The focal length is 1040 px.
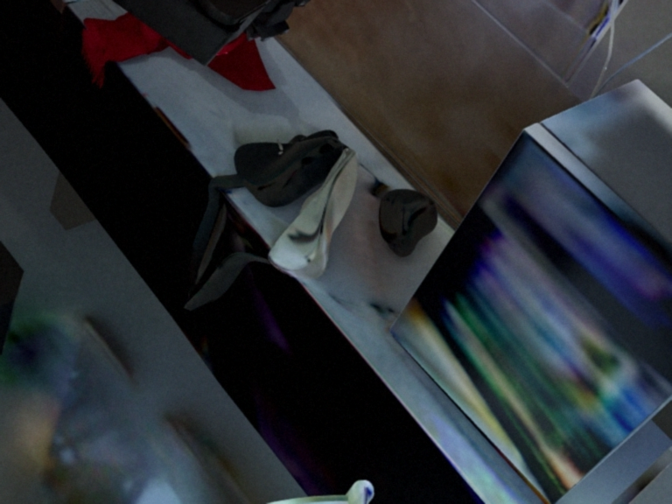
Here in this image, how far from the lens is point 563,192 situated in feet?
4.88

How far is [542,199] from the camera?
1.52 meters

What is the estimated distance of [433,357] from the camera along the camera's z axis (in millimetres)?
1782

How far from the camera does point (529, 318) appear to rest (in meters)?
1.61

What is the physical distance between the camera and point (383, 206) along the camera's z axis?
2061 millimetres

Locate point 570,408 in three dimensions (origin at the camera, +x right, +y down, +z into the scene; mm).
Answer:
(365, 243, 1616)

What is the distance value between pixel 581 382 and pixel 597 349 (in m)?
0.07

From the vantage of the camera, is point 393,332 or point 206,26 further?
point 393,332

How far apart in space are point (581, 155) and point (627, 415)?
1.289 feet

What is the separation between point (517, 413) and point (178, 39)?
0.81 metres

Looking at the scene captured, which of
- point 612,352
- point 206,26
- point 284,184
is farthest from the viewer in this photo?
point 284,184

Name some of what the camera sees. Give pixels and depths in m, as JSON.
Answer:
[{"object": "black pouch", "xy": [406, 220], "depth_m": 1.957}, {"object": "grey boxy appliance", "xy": [523, 299], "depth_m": 1.605}, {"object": "black bag", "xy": [272, 168], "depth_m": 1.963}, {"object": "cream bag", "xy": [312, 236], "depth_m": 1.894}]

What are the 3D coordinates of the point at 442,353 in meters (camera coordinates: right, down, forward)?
(0.180, 0.171, 1.764)

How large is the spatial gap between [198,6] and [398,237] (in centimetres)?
59.8

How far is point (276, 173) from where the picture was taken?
1939 millimetres

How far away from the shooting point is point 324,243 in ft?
6.19

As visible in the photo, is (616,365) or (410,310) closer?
(616,365)

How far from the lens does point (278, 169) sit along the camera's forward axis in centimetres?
194.6
